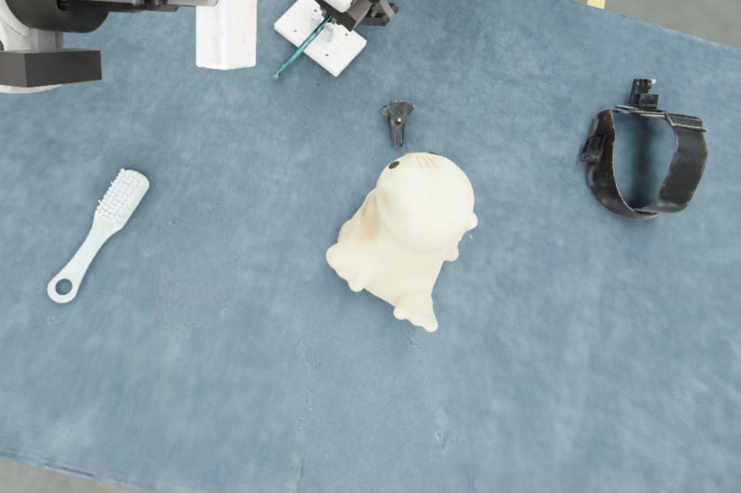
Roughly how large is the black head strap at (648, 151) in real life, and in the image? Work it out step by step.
Actual size ~ 13.9 cm
Endpoints: (602, 205), (681, 114)
Apparent size = sqrt((681 - 602)**2 + (205 - 114)**2) = 121 px
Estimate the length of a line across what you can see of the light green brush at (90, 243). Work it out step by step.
Actual size ~ 16.4 cm
Endpoints: (53, 299), (138, 172)
Apparent size = sqrt((138 - 53)**2 + (299 - 172)**2) = 153 px
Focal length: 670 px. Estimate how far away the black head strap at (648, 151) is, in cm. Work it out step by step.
Depth = focal length * actual size / apparent size = 670 * 13.9 / 121 = 77.0 cm
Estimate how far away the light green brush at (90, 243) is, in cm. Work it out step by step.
Depth = focal length * actual size / apparent size = 670 * 16.4 / 153 = 71.8 cm
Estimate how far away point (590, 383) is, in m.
0.77
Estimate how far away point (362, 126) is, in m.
0.82
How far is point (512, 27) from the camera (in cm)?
87.9
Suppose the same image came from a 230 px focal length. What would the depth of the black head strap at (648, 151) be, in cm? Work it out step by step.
Depth = focal length * actual size / apparent size = 230 * 13.9 / 121 = 26.4 cm
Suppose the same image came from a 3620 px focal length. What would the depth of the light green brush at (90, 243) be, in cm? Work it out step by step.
Depth = focal length * actual size / apparent size = 3620 * 16.4 / 153 = 388.0 cm
